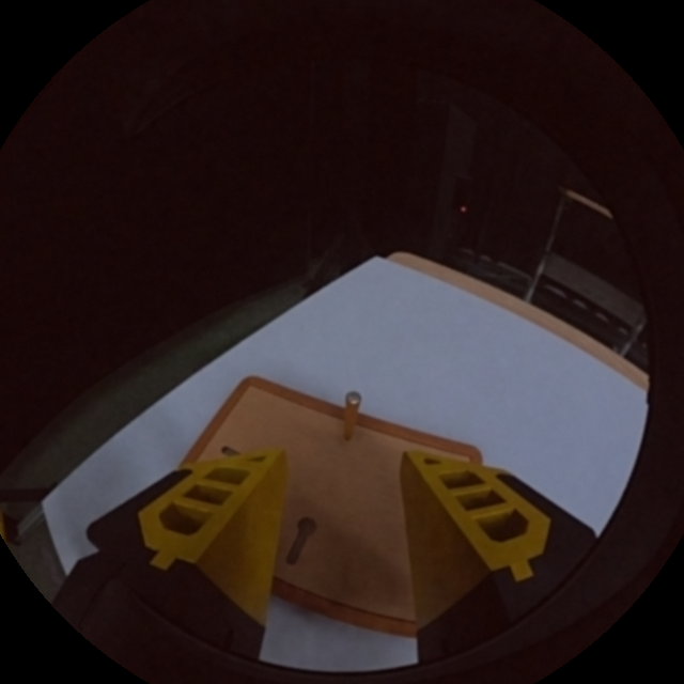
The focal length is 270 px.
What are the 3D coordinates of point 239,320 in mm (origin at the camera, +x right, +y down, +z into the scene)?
(-478, -103, 1203)

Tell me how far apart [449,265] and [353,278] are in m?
1.560

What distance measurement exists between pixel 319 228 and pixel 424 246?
587mm

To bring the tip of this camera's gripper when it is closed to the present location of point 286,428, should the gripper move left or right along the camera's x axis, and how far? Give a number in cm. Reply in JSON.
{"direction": "left", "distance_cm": 3.4}

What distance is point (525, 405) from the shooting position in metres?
0.195

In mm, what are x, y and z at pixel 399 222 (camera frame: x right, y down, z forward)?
(269, -560, 1167)

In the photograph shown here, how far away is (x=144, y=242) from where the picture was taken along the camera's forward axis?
0.662 m

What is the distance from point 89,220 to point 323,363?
0.826 meters

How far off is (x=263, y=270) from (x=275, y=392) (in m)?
1.024

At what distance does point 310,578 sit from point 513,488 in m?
0.107

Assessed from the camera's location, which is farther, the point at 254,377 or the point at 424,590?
the point at 254,377

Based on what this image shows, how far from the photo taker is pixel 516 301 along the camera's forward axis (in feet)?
1.144

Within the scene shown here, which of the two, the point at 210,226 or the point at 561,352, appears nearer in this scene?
the point at 561,352

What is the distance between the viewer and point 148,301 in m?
0.778

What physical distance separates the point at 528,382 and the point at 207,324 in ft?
4.163

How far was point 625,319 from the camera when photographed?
0.938 meters

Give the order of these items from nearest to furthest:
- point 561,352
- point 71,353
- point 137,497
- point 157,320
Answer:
1. point 137,497
2. point 561,352
3. point 71,353
4. point 157,320

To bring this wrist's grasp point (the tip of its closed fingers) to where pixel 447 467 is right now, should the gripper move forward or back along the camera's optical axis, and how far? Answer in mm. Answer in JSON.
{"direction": "back", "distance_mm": 21}

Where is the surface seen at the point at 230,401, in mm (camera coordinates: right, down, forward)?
(-76, 41, 171)

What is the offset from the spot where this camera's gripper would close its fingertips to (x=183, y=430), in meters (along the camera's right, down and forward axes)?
(-0.121, 0.024, 0.084)

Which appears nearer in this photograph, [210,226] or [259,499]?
[259,499]

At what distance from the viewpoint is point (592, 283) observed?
103.0 centimetres

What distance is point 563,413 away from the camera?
185mm

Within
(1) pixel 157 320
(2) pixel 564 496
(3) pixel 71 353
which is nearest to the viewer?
(2) pixel 564 496

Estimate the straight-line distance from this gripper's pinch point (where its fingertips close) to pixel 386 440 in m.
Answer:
0.072

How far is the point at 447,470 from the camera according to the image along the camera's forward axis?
0.067 meters

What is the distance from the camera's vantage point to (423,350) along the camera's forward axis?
244 millimetres
